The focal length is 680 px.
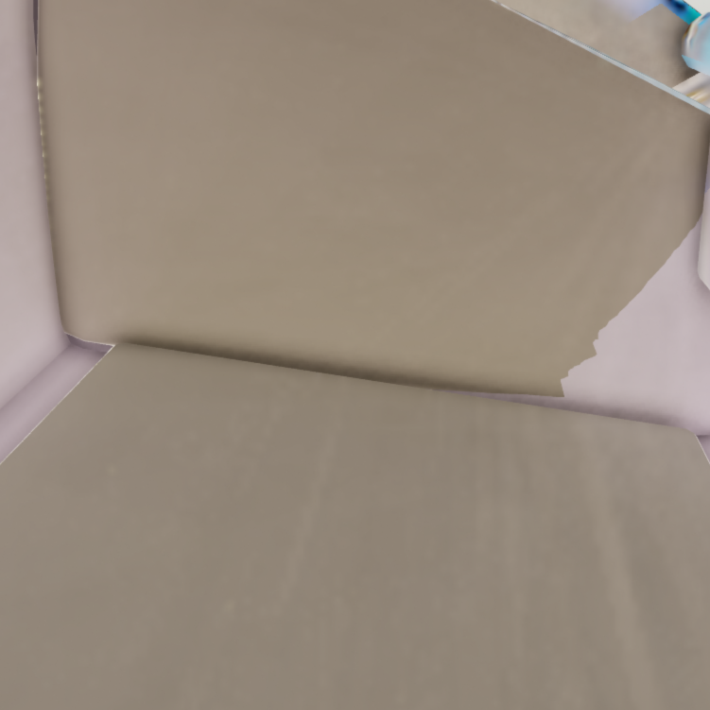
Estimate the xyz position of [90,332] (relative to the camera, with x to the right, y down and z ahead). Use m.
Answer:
(-0.137, -0.013, 0.362)

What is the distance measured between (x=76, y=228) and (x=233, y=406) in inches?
4.62

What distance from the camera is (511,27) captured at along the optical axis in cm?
26.5

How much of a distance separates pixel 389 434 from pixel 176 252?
0.137 m

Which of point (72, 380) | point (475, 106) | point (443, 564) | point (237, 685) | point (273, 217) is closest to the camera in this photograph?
point (237, 685)

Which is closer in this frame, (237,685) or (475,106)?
(237,685)

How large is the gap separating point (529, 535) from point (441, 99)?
0.183m

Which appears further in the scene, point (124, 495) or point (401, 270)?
point (401, 270)

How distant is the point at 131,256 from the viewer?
33.9 centimetres

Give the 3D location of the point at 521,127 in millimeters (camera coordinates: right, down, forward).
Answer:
(72, -99, 284)

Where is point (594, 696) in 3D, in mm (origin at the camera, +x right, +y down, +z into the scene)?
(72, 103, 209)

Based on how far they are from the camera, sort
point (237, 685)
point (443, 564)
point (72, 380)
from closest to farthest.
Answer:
point (237, 685) < point (443, 564) < point (72, 380)

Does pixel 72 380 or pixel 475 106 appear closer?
pixel 475 106

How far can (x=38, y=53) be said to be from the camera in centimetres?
29.7

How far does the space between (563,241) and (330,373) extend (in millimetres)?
137

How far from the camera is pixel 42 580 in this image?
0.756 feet

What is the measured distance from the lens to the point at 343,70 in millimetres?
284

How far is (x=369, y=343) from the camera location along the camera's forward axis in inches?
13.75

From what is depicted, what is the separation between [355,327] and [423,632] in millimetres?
161

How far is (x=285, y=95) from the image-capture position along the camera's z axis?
0.292 m

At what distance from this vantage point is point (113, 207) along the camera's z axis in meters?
0.327

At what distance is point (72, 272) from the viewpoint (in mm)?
346

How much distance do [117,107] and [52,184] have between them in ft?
0.171
